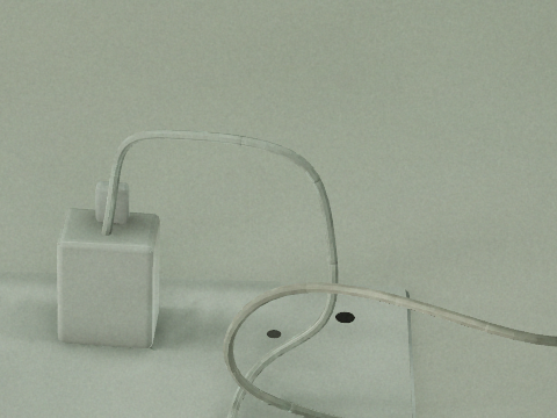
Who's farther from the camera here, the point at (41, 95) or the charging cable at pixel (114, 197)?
The point at (41, 95)

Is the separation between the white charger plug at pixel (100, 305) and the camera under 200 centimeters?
Yes

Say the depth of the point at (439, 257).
~118.3 centimeters

